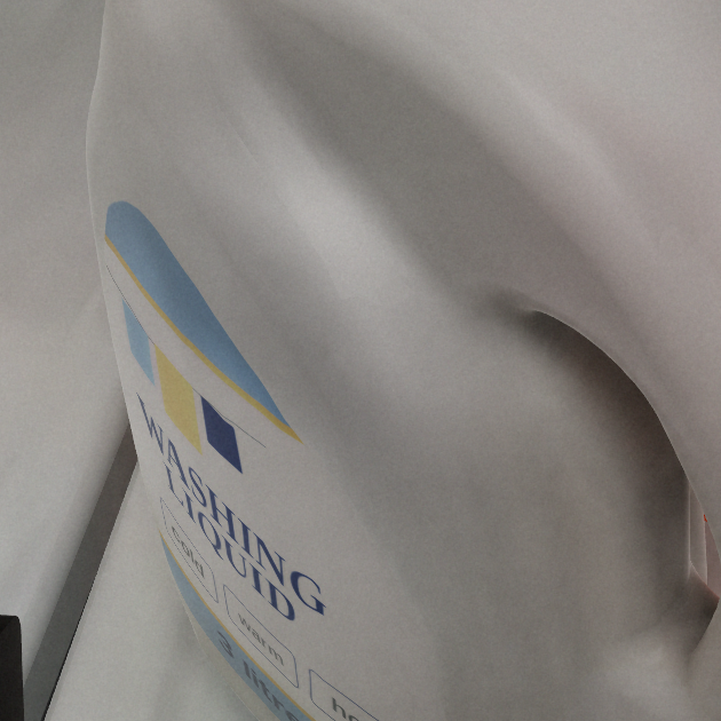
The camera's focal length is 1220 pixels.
1. From the camera, how far is the white laundry detergent jug at (395, 77)? In cm, please. Roughly is fine.
Looks like 17 cm.
2. From the camera, how far is pixel (184, 222)? In cm, please. Roughly is fine.
Looks like 22 cm.
3. From the camera, how far is pixel (561, 601)? In cm, please. Roughly is fine.
Looks like 25 cm.
4. From the camera, how far is pixel (668, 610)? In cm, please. Roughly is fine.
Looks like 25 cm.
5. From the camera, how far is pixel (597, 589)? In cm, please. Roughly is fine.
Looks like 24 cm.
6. From the camera, how far is pixel (469, 588)? In cm, please. Roughly is fine.
Looks like 23 cm.
7. Say the depth of pixel (330, 30). In cm, please. Roughly is fine.
Roughly 18 cm.
8. How far away does pixel (453, 23) sit from the point where this was shot? In cm, please. Roughly is fine.
17 cm, roughly.
